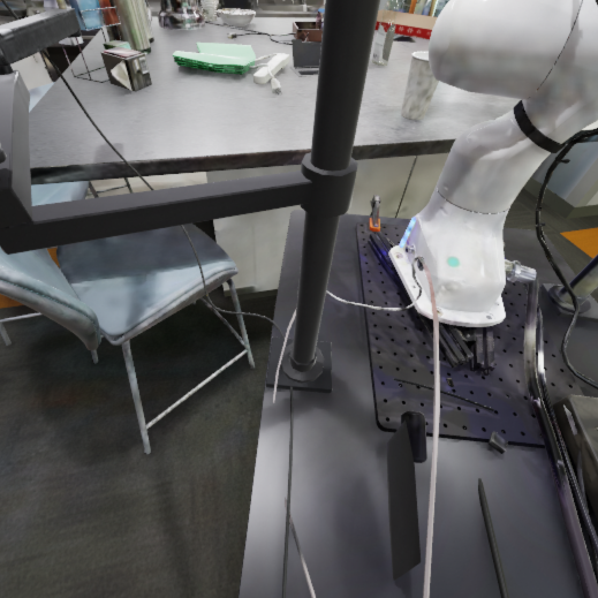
dist the clear plastic bottle at (387, 13) to the paper cup at (414, 93) ... 58.2 cm
range delta the point at (189, 470) minus the paper cup at (414, 93) ... 35.0 cm
the point at (466, 20) distance to camera ... 32.9 cm
range offset the point at (210, 22) behind the point at (113, 456) ... 44.6 cm
depth reading for the point at (7, 429) ... 121.2 cm
the clear plastic bottle at (387, 13) camera range ... 111.7 cm
the point at (152, 400) depth estimate ... 132.1 cm
